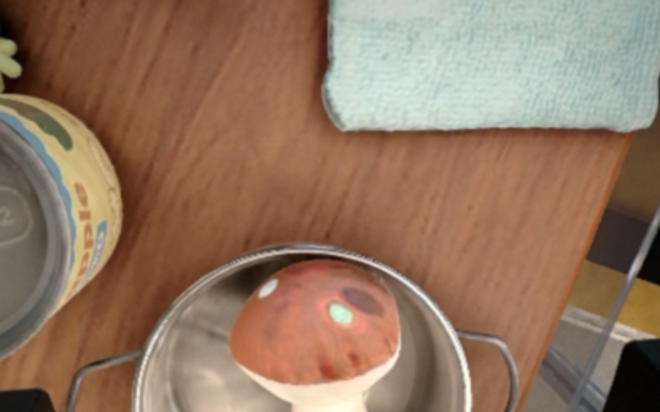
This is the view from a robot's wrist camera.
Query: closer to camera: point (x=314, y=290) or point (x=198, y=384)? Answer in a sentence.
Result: It looks like point (x=314, y=290) is nearer.
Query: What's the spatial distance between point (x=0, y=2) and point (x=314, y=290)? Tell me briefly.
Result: About 5.0 inches, straight-line.
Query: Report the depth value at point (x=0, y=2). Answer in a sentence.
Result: I'd estimate 7.9 inches.
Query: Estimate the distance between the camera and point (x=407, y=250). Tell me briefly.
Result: 8.8 inches.
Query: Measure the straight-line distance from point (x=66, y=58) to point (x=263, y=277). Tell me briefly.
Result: Estimated: 3.6 inches.
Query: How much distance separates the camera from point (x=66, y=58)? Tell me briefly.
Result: Looks like 8.1 inches.
